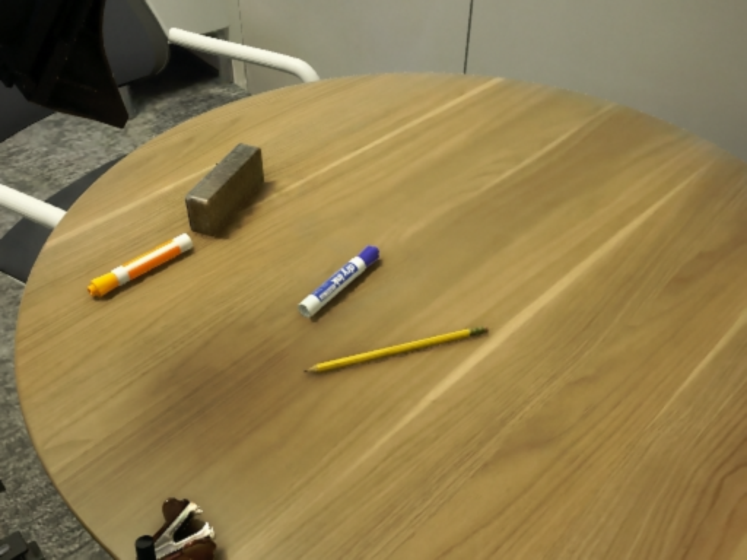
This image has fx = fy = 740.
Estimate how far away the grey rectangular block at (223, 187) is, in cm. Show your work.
Physical size ≈ 5.6 cm
Edges: (208, 172), (241, 204)
Size in pixels = sqrt((241 - 208)^2 + (204 - 172)^2) = 46 px
Distance = focal length * physical size / size in pixels = 740 * 5.6 / 46 = 90.1 cm
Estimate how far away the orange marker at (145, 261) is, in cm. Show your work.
Physical size ≈ 9.1 cm
Edges: (116, 277), (190, 239)
Size in pixels = sqrt((190 - 116)^2 + (277 - 239)^2) = 83 px
Distance = focal length * physical size / size in pixels = 740 * 9.1 / 83 = 81.1 cm
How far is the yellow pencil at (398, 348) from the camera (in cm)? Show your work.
Physical size ≈ 18.7 cm
Edges: (303, 371), (488, 328)
Size in pixels = sqrt((488 - 303)^2 + (371 - 328)^2) = 190 px
Distance = focal length * physical size / size in pixels = 740 * 18.7 / 190 = 72.8 cm
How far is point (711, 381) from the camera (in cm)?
68.5
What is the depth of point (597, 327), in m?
0.737
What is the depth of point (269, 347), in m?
0.710
